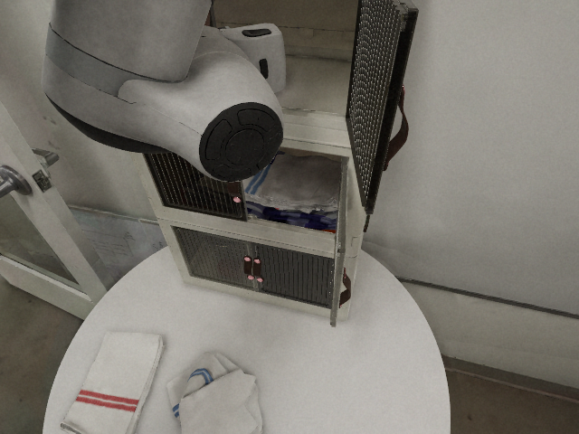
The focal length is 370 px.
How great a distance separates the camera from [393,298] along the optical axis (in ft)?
3.212

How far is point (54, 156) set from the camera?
1.020 meters

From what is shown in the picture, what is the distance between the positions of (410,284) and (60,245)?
3.806 ft

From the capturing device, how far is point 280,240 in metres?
0.769

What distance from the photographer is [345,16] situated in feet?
2.283

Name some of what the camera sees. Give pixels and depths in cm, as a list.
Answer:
- white towel (227, 386): 79.6 cm
- folded towel (307, 211): 76.2 cm

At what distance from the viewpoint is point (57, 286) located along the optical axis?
1.533 metres

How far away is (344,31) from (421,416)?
0.810 metres

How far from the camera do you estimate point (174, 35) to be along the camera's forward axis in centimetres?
24.5

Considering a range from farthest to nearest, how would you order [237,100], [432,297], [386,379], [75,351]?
[432,297]
[75,351]
[386,379]
[237,100]

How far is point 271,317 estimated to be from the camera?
950 mm

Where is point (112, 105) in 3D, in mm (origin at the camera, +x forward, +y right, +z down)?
(252, -122, -77)

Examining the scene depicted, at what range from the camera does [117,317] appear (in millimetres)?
962

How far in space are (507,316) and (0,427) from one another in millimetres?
1965

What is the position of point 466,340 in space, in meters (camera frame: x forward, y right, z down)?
(1.395, 0.675, 0.472)

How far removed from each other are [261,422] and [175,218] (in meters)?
0.475

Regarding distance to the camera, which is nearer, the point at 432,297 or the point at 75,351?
the point at 75,351

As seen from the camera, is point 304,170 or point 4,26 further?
point 4,26
